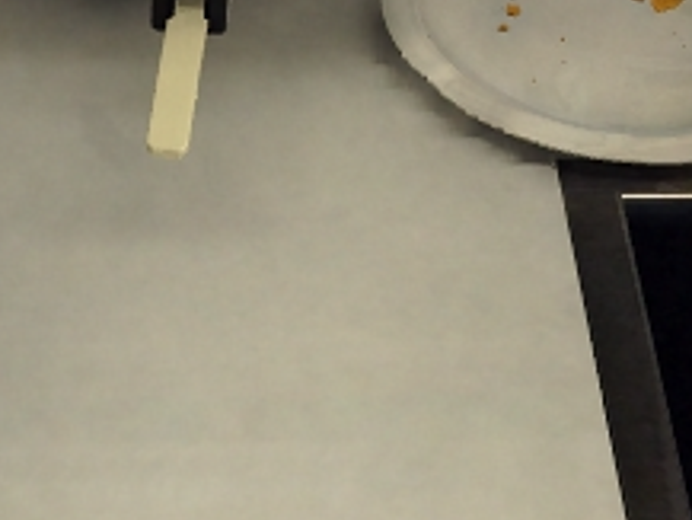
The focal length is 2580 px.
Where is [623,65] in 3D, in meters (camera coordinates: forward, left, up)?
(0.797, -0.085, 0.060)

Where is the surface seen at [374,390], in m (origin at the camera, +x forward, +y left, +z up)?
(0.691, -0.008, -0.035)

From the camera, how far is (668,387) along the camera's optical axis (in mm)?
1076

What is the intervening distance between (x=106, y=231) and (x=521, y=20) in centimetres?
16.1

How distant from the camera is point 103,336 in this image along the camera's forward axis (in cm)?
70.0

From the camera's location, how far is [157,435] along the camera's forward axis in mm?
675

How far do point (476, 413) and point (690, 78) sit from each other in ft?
0.527

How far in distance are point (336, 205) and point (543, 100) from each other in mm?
80

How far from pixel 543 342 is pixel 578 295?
0.074ft

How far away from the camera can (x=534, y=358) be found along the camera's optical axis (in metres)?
0.704

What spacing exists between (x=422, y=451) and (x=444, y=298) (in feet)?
0.193

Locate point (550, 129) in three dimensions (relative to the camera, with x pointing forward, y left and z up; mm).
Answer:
(753, -59, 38)

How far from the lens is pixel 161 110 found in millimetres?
688

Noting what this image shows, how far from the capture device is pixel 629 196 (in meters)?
0.754

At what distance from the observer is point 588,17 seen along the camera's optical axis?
2.671 feet

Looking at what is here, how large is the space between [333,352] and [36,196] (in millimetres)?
104

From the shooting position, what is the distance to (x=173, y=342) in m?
0.700

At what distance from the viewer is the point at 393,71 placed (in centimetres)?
79.1
